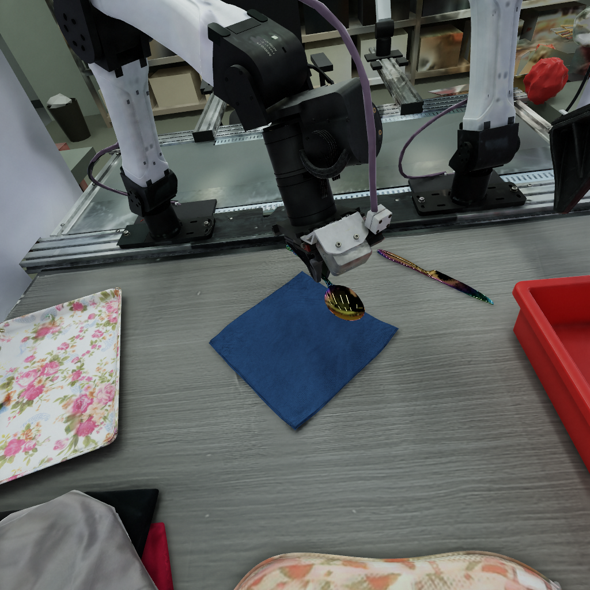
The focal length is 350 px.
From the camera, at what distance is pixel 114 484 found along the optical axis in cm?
41.4

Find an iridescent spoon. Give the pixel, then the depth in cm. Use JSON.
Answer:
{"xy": [340, 298], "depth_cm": 47.1}

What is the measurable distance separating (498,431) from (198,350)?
1.327ft

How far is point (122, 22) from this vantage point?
424 millimetres

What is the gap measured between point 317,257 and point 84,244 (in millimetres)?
628

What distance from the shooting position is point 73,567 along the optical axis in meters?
0.311

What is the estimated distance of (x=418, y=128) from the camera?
957mm

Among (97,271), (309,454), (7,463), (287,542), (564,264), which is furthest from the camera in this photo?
(97,271)

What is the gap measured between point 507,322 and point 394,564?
1.124ft

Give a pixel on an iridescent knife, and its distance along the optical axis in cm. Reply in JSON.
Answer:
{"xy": [456, 286], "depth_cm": 55.3}

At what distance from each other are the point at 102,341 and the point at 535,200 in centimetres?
81.4

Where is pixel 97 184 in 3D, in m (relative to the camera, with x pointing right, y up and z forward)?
(-0.396, 0.222, 0.711)

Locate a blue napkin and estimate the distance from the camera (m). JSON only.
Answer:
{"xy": [267, 348], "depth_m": 0.517}

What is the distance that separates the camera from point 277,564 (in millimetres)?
324

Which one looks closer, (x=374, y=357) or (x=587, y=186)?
(x=587, y=186)

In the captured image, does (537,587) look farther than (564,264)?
No

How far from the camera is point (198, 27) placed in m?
0.322

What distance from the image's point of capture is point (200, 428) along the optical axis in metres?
0.447

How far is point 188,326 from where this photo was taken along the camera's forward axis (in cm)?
56.9

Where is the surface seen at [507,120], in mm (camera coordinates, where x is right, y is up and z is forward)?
(336, 277, 561)
